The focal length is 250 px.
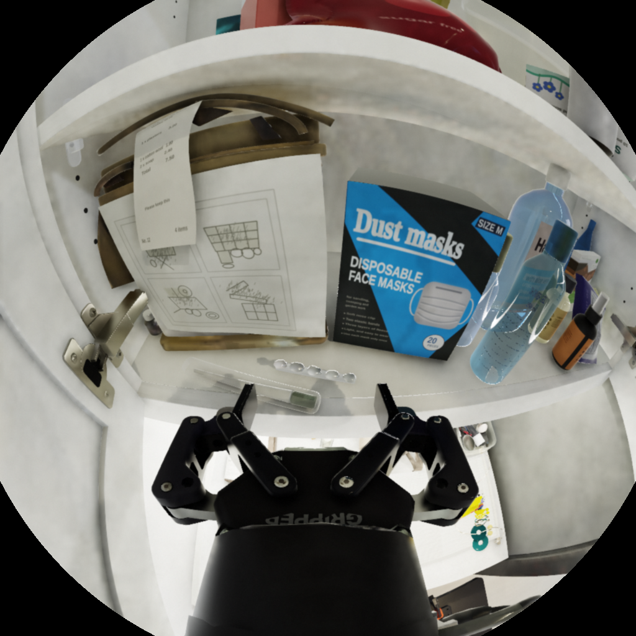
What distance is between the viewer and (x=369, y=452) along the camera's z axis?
0.317 feet

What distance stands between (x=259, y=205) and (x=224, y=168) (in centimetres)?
3.5

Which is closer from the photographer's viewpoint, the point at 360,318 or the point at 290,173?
the point at 290,173

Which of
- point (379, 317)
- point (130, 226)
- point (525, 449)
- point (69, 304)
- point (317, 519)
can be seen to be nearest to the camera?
point (317, 519)

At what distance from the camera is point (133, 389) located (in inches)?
7.36

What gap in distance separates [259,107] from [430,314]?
21.1 centimetres

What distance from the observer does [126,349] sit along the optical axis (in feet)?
0.69

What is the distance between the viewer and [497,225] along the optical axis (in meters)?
0.14

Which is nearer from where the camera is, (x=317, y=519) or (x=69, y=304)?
(x=317, y=519)

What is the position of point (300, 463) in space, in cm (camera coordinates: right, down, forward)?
(-0.8, 6.6, 9.8)

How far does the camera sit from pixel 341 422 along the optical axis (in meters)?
0.21

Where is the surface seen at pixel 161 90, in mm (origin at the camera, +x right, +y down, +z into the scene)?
(-87, -127, 74)

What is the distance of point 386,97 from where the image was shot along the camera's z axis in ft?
0.43

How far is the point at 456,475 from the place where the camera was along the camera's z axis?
0.262ft

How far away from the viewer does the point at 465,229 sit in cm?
15.3

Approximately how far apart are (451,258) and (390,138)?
0.25 m

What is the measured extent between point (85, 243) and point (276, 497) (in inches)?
9.50
